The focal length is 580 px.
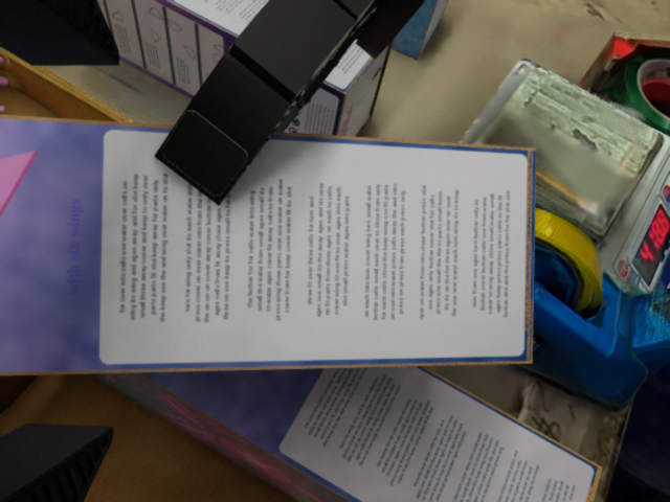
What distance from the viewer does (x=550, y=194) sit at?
17.69 inches

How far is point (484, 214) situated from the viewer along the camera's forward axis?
0.222 m

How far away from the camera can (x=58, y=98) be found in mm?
480

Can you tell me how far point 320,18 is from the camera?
0.604 feet

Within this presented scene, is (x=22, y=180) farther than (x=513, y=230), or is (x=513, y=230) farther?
(x=513, y=230)

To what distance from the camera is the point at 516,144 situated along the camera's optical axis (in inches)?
18.42

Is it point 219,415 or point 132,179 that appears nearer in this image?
point 132,179

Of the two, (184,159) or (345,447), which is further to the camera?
(345,447)

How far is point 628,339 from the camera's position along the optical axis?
0.413 metres

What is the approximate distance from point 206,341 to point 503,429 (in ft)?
0.642

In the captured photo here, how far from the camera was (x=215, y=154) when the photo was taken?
190 millimetres

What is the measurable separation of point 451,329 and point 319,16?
12.2cm

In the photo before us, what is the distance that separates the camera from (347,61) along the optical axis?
0.451m

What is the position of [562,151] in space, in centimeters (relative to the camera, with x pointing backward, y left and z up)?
(-47.0, -18.6, 8.2)

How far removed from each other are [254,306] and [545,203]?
1.030 feet

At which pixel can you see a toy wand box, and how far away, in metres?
[432,280], 0.218 metres

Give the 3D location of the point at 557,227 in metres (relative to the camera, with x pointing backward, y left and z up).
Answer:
(-0.375, -0.145, 0.015)
